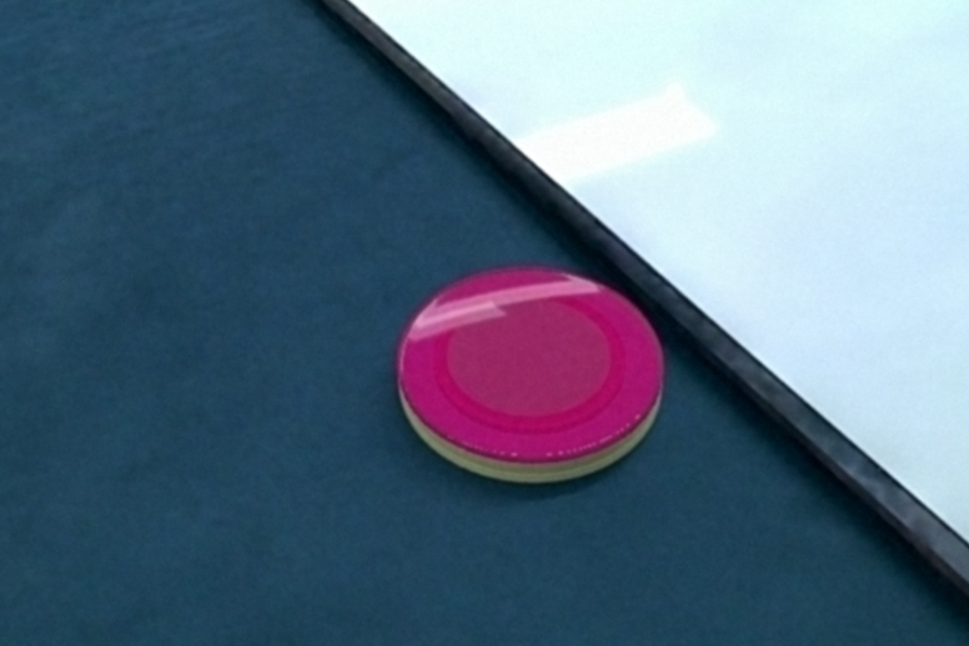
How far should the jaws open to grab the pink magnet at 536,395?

3.0 cm

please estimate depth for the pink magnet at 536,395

11.2 cm

